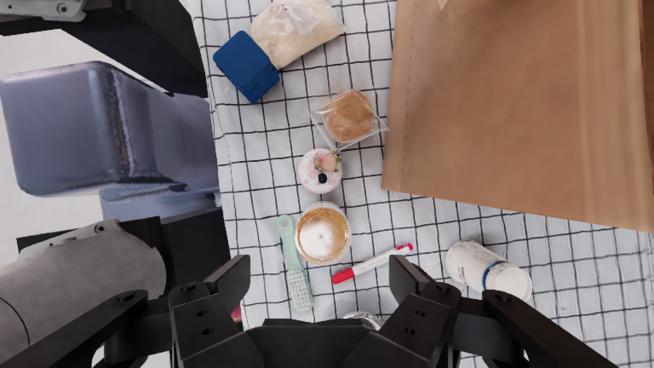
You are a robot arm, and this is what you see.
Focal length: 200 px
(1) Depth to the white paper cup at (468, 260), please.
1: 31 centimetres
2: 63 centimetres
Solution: 1
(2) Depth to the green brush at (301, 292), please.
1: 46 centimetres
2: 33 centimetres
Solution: 2
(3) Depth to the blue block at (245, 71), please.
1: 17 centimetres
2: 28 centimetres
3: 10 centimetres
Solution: 2
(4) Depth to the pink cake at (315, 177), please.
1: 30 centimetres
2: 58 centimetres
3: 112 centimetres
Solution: 1
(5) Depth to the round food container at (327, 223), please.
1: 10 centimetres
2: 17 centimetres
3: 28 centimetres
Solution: 3
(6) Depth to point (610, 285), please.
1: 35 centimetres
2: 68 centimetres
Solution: 1
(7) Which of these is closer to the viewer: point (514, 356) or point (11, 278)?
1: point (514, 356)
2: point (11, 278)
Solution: 1
